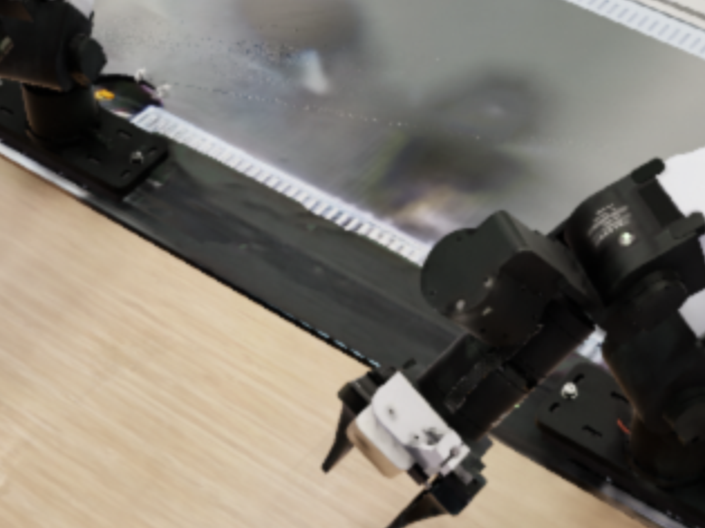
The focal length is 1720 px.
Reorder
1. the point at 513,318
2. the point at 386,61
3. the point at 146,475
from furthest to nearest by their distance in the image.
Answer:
the point at 386,61 > the point at 146,475 > the point at 513,318

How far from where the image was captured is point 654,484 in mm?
1261

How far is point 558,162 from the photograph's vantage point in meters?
1.531

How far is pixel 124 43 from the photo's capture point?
1.652 metres

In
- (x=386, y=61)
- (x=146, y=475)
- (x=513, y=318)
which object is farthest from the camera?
(x=386, y=61)

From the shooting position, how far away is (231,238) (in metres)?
1.471

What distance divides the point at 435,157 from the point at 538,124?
4.02 inches

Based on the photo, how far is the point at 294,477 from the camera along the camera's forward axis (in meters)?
1.297

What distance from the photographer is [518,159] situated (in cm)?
153.3

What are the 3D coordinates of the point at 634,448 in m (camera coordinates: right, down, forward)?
(0.205, 0.135, 1.264)

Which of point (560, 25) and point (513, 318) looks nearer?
point (513, 318)

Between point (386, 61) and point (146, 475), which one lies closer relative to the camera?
point (146, 475)

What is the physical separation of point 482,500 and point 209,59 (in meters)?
0.561

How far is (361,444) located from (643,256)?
0.672ft

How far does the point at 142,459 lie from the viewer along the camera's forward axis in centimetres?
131.0

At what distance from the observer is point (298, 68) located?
1623 mm

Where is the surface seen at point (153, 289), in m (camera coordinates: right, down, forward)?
(-0.167, 0.021, 1.431)

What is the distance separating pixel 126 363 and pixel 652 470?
1.386 feet

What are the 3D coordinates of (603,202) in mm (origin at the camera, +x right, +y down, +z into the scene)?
(156, -38, 1087)

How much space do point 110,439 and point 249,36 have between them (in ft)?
1.618

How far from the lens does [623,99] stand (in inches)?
62.43

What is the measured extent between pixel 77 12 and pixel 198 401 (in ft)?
1.144
